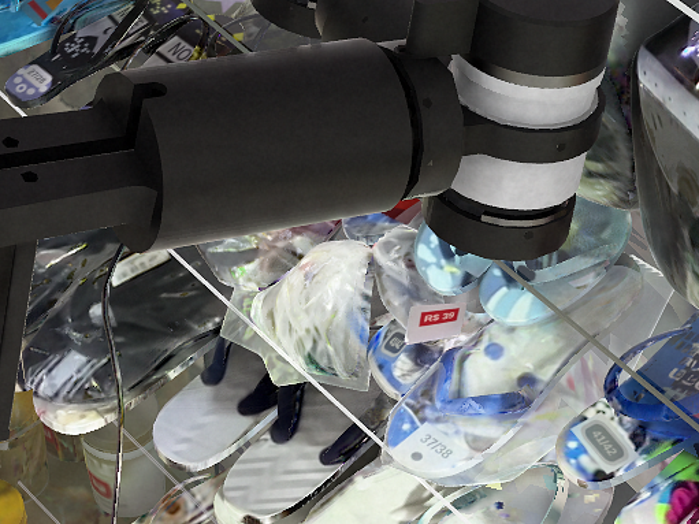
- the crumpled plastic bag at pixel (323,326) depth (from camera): 189 cm
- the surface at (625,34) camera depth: 150 cm
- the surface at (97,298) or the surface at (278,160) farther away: the surface at (97,298)
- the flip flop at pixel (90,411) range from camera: 230 cm
